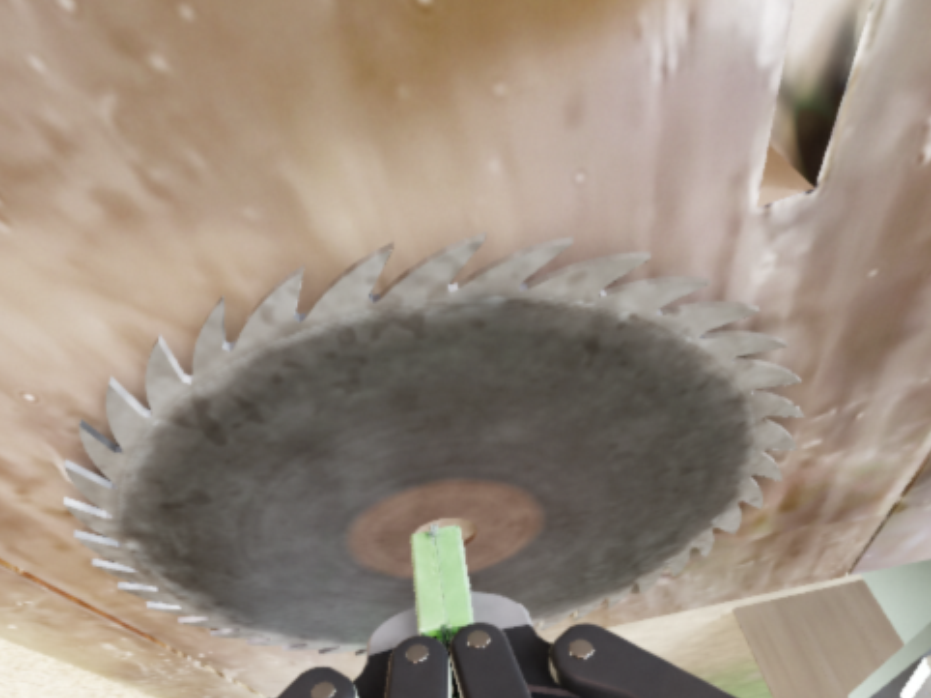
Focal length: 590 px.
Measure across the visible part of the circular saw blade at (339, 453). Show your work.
Physical size ~ 23.4 cm
Endpoints: (77, 488), (778, 395)
Size in the image = sqrt((778 - 77)**2 + (488 - 395)**2) = 707 px
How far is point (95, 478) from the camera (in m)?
0.194
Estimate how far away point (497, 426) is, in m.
0.195
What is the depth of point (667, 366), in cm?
18.2
